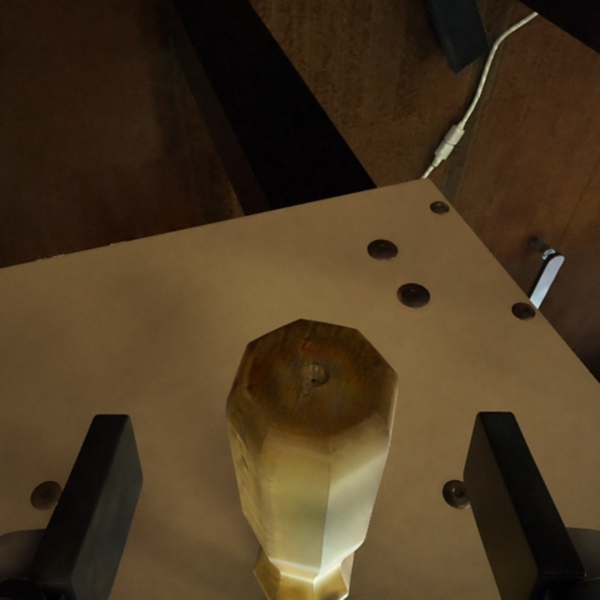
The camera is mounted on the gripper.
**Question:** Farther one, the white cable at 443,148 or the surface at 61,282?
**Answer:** the white cable at 443,148

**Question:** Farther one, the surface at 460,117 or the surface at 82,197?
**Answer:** the surface at 460,117

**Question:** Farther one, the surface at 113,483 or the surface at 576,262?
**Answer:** the surface at 576,262

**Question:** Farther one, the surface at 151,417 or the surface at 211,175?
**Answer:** the surface at 211,175

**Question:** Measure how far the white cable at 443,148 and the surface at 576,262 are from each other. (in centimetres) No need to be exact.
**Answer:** 77 centimeters

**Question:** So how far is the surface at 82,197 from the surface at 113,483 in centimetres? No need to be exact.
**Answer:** 97 centimeters

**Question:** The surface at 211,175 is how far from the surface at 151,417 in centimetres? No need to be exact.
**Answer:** 80 centimeters

